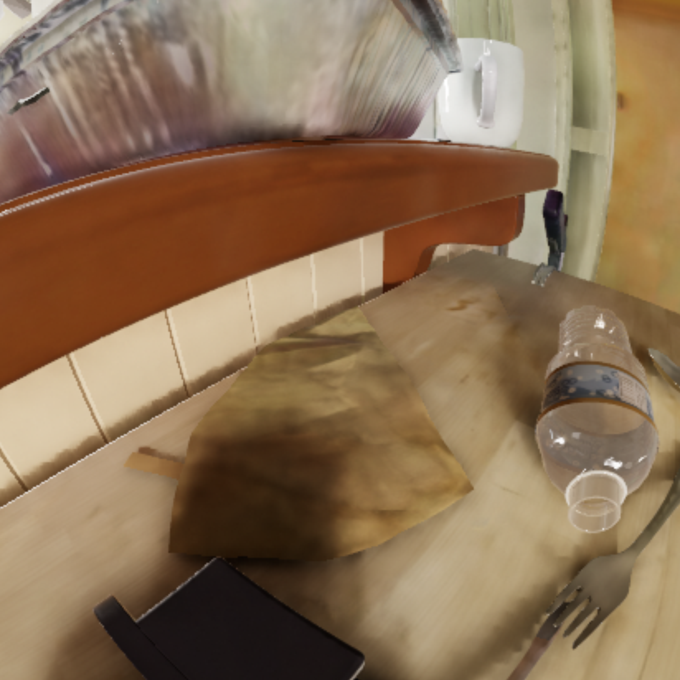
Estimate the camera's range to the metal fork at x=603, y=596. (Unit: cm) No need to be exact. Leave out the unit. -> 12
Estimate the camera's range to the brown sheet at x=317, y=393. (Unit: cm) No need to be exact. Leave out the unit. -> 25
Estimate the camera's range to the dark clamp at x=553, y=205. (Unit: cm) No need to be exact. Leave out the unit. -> 40
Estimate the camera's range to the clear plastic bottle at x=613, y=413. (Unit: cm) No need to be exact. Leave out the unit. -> 16
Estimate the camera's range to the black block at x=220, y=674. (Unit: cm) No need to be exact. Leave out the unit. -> 7
